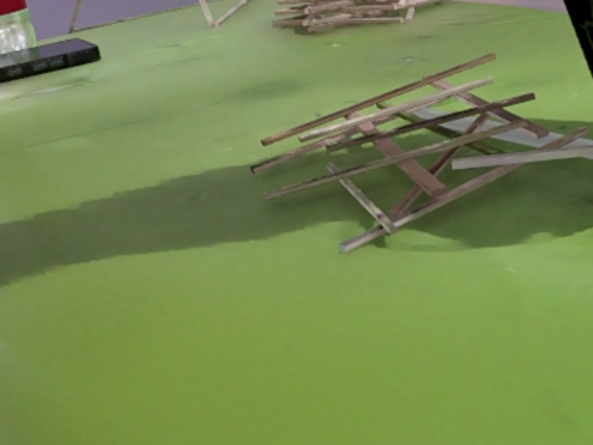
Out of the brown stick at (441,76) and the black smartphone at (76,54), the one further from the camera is the black smartphone.
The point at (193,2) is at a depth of 2265 mm.
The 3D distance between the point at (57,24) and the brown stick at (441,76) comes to 1667 mm.
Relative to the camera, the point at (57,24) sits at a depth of 2162 mm.
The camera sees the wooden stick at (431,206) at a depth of 438 mm.
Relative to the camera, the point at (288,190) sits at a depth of 493 mm.
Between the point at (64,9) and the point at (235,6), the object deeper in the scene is the point at (64,9).
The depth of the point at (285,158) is 548 mm.
